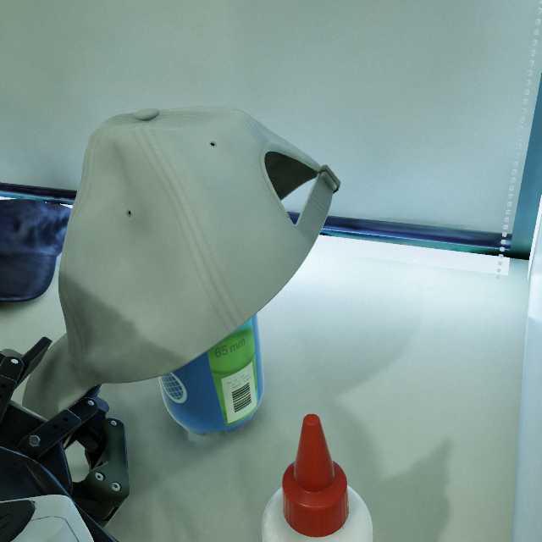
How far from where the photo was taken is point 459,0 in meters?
0.430

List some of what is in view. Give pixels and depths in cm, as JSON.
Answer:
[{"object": "light gray hat", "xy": [154, 309], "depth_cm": 24.3}]

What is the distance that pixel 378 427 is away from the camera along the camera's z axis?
35.9 centimetres

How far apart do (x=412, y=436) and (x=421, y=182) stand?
26.8cm

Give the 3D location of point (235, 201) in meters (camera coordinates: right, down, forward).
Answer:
(-0.017, -0.033, 0.246)

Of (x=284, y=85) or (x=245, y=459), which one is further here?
(x=284, y=85)

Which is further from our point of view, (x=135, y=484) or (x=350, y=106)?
(x=350, y=106)

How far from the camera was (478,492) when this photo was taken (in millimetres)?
308

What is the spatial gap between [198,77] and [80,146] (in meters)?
0.219

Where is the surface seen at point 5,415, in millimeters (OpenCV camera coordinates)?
(-141, 76, 270)

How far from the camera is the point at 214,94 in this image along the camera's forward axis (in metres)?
0.566

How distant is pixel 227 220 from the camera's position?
0.237m

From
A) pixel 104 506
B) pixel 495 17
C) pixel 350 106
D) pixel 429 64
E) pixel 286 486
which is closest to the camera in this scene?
pixel 286 486

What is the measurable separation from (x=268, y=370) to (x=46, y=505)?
0.271 meters

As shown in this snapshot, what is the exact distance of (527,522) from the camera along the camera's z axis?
0.223m

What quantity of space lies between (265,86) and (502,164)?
0.249m

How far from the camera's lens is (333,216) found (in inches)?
22.60

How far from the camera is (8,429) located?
10.34 inches
